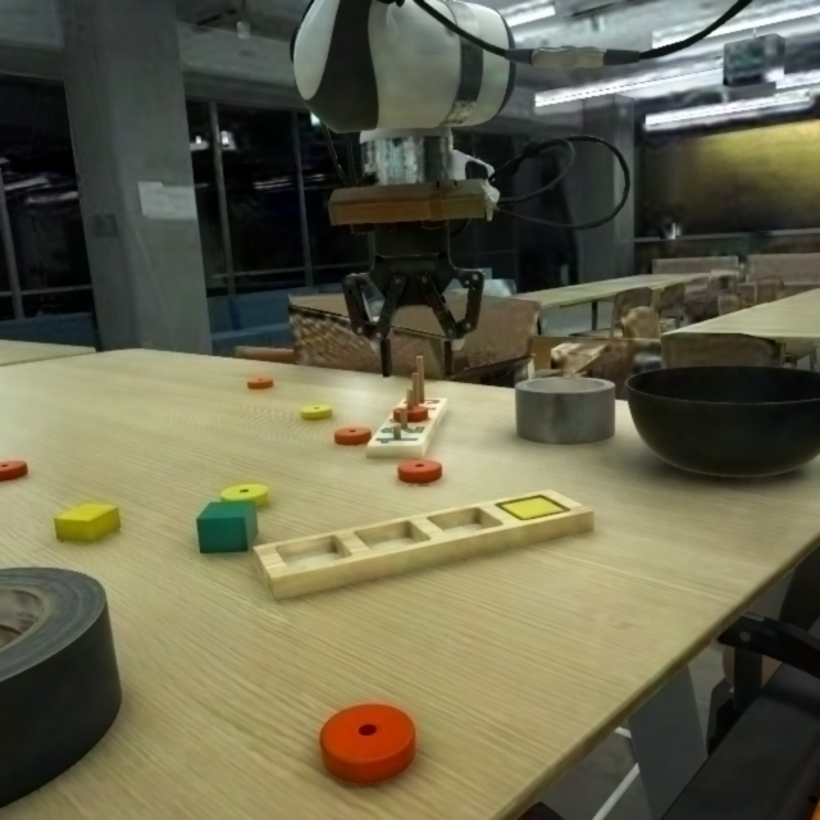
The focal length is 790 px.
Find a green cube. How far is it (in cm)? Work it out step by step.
Position in the image: (231, 527)
Edge pixels: (197, 528), (257, 525)
Size in the image = √((257 − 197)² + (528 − 525)²) = 60 px
Physical size ≈ 4.2 cm
Distance = focal length × physical size ÷ size in the image = 790 × 4.2 ÷ 60 = 55.3 cm
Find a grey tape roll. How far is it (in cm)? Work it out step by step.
Position in the image: (542, 401)
Edge pixels: (515, 410), (614, 410)
Size in the image = 614 − 515 = 99 px
Physical size ≈ 9.3 cm
Distance = focal length × physical size ÷ size in the image = 790 × 9.3 ÷ 99 = 74.2 cm
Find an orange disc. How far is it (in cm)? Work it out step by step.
Position in the image: (382, 752)
Edge pixels: (320, 743), (416, 743)
Size in the image = 416 − 320 = 96 px
Physical size ≈ 3.6 cm
Distance = focal length × physical size ÷ size in the image = 790 × 3.6 ÷ 96 = 29.6 cm
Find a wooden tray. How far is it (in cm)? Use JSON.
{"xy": [346, 559], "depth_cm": 45.8}
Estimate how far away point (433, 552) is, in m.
0.474
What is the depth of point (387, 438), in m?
0.740
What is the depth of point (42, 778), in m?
0.295
